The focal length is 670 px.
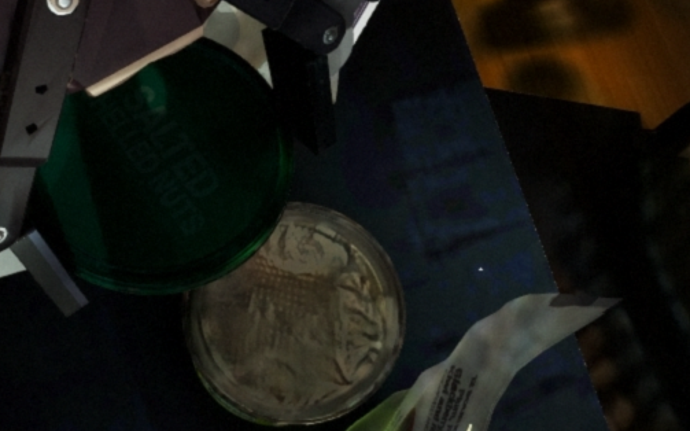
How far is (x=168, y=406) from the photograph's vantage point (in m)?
0.287

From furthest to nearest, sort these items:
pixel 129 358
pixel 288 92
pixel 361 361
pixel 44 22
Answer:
pixel 129 358
pixel 361 361
pixel 288 92
pixel 44 22

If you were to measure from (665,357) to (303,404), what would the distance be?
536 millimetres

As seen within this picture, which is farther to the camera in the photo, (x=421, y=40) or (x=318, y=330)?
(x=421, y=40)

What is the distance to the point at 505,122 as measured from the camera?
0.722 meters

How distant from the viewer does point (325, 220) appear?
0.881 feet

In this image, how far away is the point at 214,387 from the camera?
234mm

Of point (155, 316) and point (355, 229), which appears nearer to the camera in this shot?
point (355, 229)

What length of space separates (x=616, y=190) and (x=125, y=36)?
2.177 ft

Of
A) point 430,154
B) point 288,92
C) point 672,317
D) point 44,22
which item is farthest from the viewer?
point 672,317

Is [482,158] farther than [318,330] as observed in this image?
Yes

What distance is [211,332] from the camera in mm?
244

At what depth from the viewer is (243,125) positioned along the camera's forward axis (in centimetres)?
21.3

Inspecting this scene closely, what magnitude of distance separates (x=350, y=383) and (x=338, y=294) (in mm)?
34

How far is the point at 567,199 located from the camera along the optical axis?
2.307 feet

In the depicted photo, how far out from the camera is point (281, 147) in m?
0.213

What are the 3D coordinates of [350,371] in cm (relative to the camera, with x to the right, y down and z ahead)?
(0.2, 5.9, 25.0)

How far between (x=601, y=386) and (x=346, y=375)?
47.1cm

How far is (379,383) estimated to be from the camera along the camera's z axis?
0.247 metres

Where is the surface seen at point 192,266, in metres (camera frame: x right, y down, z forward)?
(-0.045, 0.015, 0.194)

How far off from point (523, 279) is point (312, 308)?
0.134 meters

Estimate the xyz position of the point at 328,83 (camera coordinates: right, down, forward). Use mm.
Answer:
(-5, -38, 193)

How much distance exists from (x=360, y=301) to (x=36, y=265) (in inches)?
5.14
